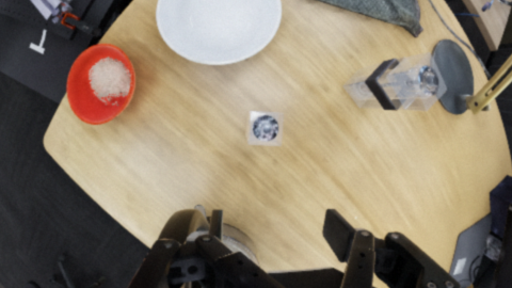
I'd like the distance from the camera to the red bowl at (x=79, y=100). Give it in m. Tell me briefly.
About 0.283 m.
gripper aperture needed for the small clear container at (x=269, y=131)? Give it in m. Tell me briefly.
Just about 0.039 m.
